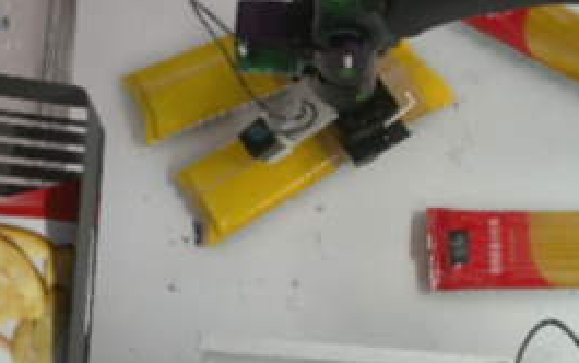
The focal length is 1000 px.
[request] What's the depth to the red pasta bag located at (492, 259), in inches? Return JSON.
[reply] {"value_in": 39.3}
[request] The spot at (540, 355) nearer to the lens than the spot at (12, 298)? Return JSON.
[reply] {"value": false}
[request] The spot at (411, 315) — depth, in inches? Return JSON.
[reply] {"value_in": 39.6}
